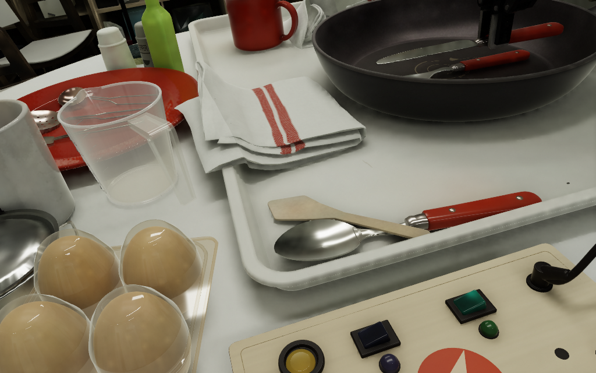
In three-dimensional space, how far apart are the spoon seen at (x=323, y=240) and the wooden utensil seen at (x=312, y=207) in cm?
=> 3.7 centimeters
Could you figure out which of the spoon seen at (x=323, y=240) and the spot at (x=337, y=159) is farther away?
=> The spot at (x=337, y=159)
Give me the range from the camera to the wooden utensil seen at (x=312, y=207). I need it in cm.
=> 34.1 centimeters
the depth at the clear plastic cup seen at (x=121, y=166) in cm?
=> 35.1 centimeters
Does the camera see the knife seen at (x=447, y=46) from a shorter distance than the small steel pot seen at (x=38, y=213)? True or false?
=> False
I'm checking: the spot at (x=119, y=216) further than 60 centimeters from the camera? True or false?
=> False
The spot at (x=31, y=128) and the red mug seen at (x=247, y=23): which is further from the camera?
=> The red mug seen at (x=247, y=23)
